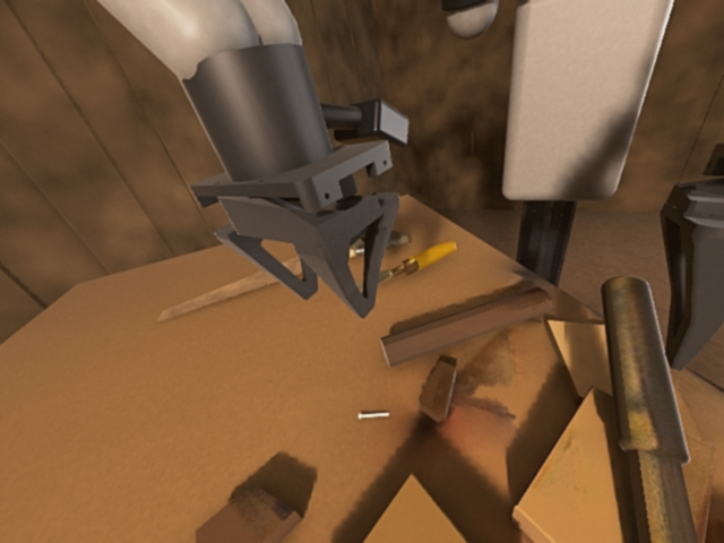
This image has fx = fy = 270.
real distance the offcut at <441, 380> to the chisel at <433, 252> (m) ... 0.242
the chisel at <433, 252> z distance from camera (m) ... 0.467
camera range to the offcut at <441, 380> (m) ... 0.280
3D distance between the spot at <602, 82> and the spot at <661, 320> (m) ... 1.392
